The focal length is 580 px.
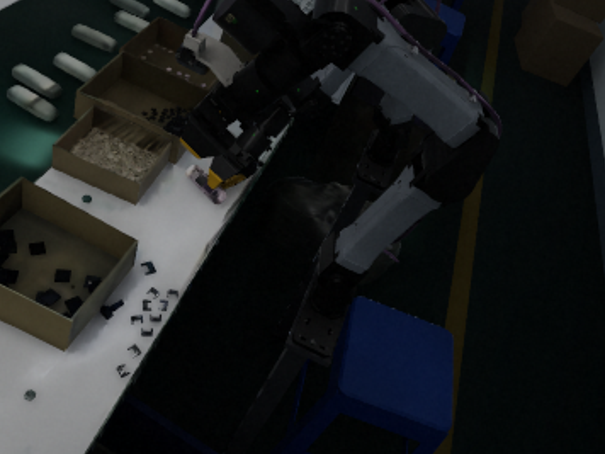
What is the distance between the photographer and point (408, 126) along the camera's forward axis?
1.245 metres

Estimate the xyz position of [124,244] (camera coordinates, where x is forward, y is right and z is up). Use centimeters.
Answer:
(93.7, -28.3, -2.6)

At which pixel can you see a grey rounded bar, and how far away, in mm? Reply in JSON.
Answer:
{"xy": [102, 43], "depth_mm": 1302}

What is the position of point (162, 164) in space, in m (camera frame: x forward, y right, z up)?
(1.110, -0.267, 0.121)

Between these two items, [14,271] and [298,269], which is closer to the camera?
[14,271]

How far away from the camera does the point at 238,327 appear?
1895 mm

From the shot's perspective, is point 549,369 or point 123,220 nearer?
point 123,220

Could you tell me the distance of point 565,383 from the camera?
2190 mm

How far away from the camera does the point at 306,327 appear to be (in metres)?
0.980

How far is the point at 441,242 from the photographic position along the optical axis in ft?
8.129

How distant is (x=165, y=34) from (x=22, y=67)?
341mm

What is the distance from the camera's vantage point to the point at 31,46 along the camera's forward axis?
1.249m

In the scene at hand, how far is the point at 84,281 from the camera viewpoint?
0.925 m

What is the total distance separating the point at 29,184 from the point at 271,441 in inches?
42.34

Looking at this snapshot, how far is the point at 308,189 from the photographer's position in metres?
2.022

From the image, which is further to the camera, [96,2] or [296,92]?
[96,2]

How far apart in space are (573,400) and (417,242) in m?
0.816

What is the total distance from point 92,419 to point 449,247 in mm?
1911
